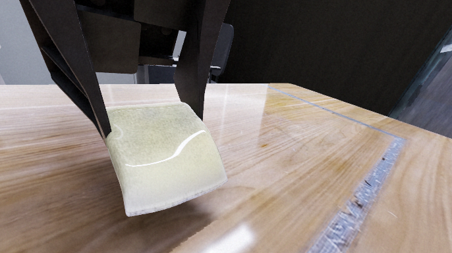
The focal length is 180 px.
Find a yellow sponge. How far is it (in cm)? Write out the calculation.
Position in the image: (155, 135)
Edge pixels: (112, 164), (212, 136)
Apparent span = sqrt((212 - 112)^2 + (164 - 136)^2) = 104 px
Real span ≈ 7.0 cm
Depth = focal length * real span / apparent span = 180 * 7.0 / 104 = 12.1 cm
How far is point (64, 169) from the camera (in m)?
0.162
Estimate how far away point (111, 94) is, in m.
0.331
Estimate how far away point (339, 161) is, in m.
0.267
